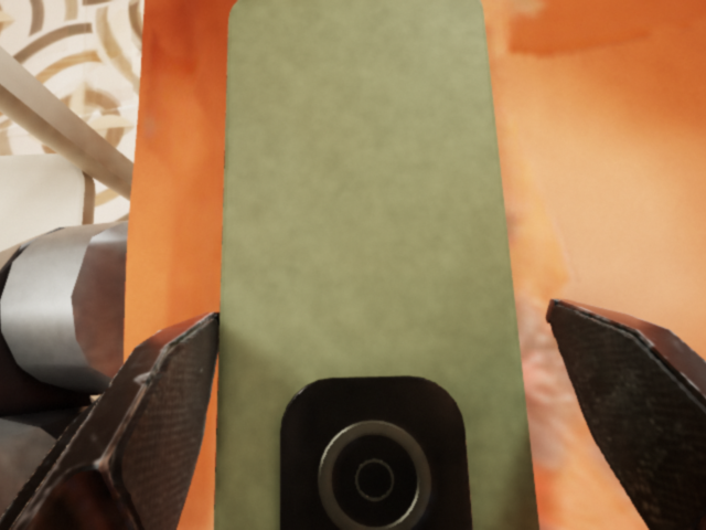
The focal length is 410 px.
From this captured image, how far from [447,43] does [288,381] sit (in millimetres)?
99

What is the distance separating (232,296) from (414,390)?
0.049 metres

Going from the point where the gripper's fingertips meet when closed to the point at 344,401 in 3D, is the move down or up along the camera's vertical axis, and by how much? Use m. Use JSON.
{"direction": "down", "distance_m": 0.020}

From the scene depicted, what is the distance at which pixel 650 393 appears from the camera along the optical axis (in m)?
0.072

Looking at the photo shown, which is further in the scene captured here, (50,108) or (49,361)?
(50,108)

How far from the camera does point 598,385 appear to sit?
0.086 meters

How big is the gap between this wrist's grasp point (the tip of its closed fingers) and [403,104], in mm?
55

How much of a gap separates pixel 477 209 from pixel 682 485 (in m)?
0.065

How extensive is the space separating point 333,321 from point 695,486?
0.225ft

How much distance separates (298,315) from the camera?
0.323ft

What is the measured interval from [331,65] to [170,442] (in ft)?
0.323

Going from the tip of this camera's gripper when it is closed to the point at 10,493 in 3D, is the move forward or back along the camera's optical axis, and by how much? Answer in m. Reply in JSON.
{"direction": "forward", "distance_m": 0.031}

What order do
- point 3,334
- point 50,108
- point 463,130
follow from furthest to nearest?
point 50,108 > point 3,334 > point 463,130

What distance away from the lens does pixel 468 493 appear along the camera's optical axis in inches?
3.57

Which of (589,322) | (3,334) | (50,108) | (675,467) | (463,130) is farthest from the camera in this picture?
(50,108)

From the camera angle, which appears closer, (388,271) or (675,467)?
(675,467)

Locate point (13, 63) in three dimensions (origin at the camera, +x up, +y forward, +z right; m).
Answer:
(0.173, 0.339, -0.292)

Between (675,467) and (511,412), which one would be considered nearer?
(675,467)

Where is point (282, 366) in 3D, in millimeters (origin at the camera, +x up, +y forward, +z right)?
(-24, 96, -17)

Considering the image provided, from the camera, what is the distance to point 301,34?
0.113 m

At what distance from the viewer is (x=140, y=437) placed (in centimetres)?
5.9

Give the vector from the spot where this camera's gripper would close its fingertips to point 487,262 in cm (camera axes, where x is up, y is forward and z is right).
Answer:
(1.2, -0.4, 2.6)

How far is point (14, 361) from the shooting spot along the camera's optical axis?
182 millimetres

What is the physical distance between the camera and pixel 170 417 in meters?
0.071

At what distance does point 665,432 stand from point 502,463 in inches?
1.37

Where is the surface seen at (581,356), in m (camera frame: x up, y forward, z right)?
(-0.020, 0.092, 0.050)

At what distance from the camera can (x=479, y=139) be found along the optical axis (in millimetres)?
108
